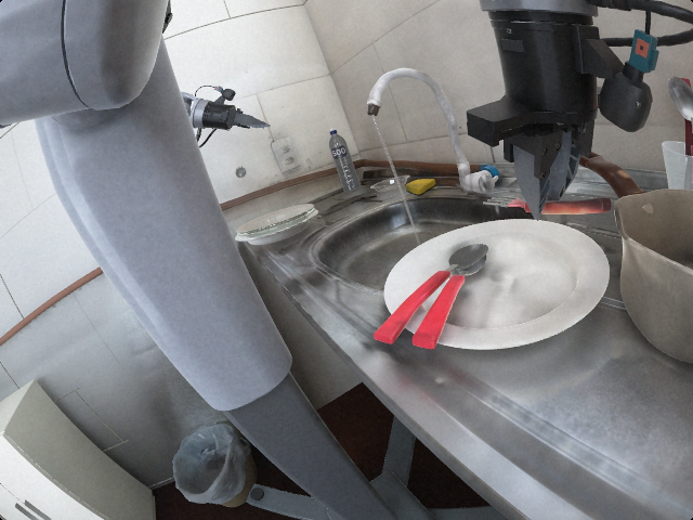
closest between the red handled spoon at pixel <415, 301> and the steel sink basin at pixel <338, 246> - The red handled spoon
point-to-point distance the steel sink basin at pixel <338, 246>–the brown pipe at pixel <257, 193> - 43.2cm
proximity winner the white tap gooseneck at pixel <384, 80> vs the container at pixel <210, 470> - The white tap gooseneck
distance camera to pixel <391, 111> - 84.2cm
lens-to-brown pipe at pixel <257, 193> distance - 96.1cm
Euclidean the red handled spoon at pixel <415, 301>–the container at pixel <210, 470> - 125.2cm
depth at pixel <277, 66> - 91.2cm
